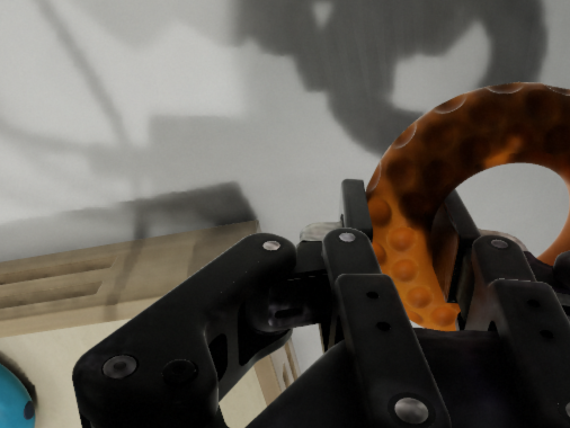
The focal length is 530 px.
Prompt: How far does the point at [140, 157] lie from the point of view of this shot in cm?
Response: That's 24.7 cm.

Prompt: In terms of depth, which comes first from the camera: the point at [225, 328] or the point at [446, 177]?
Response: I'd say the point at [225, 328].

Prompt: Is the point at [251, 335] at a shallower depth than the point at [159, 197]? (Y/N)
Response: Y

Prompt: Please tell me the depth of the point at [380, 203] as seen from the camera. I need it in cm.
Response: Roughly 15.8 cm.

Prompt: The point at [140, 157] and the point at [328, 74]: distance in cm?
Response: ~9.4 cm

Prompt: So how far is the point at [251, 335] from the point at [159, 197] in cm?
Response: Just about 14.1 cm.

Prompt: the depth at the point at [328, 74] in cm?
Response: Approximately 22.5 cm.

